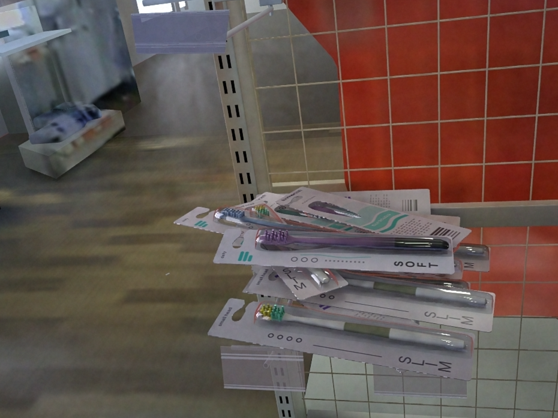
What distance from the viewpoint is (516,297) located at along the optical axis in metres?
0.855

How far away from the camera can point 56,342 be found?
1.600 m

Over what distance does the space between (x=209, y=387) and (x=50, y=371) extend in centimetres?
47.5

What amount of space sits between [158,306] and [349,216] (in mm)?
1212

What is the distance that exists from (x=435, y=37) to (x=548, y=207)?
0.846 feet

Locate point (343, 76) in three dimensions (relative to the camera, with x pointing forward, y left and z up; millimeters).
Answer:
(750, -89, 183)

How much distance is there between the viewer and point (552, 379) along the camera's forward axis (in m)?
1.056

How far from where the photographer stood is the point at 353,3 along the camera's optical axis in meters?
0.706

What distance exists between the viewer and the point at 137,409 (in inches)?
51.87

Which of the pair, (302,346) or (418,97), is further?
(418,97)

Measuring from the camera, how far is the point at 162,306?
5.553ft

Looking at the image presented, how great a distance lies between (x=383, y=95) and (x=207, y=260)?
1.269 metres

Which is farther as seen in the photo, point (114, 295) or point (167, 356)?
point (114, 295)

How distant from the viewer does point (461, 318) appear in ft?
1.563

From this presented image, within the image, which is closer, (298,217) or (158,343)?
(298,217)

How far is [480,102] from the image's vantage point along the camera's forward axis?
0.733 meters

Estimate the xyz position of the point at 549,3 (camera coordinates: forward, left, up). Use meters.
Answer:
(0.664, -0.332, 0.252)

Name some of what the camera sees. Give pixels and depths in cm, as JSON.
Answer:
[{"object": "display hook label holder", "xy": [179, 31], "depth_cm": 37.1}, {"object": "packet", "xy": [451, 351], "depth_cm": 43.9}]
